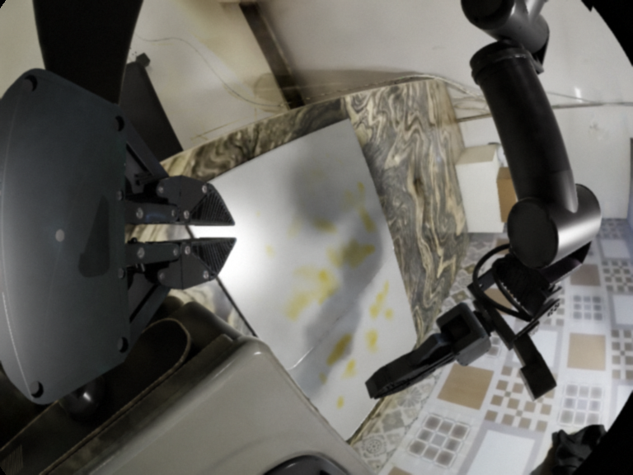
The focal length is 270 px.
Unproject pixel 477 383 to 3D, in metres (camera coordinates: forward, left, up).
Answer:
(0.486, -0.377, -0.342)

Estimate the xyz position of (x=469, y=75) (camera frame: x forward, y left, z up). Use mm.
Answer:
(778, -580, 614)

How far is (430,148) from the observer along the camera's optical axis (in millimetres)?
704

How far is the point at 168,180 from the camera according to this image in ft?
0.364

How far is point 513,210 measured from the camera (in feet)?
0.767

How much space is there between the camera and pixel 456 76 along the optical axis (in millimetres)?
814

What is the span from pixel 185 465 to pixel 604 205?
1368 millimetres

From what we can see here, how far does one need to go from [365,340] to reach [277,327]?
0.219 m

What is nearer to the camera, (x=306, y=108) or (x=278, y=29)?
(x=306, y=108)

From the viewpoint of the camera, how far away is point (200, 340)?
17.3 centimetres

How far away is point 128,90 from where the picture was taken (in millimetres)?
675

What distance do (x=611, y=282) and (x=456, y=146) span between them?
2.432 feet

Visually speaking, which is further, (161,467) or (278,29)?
(278,29)

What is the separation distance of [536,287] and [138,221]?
0.368m

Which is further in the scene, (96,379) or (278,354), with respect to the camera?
(278,354)

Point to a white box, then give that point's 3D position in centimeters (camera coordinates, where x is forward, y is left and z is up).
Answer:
(485, 203), at (84.2, -61.6, 12.4)

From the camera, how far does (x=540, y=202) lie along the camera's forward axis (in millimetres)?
195

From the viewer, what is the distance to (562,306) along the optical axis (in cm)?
51.4
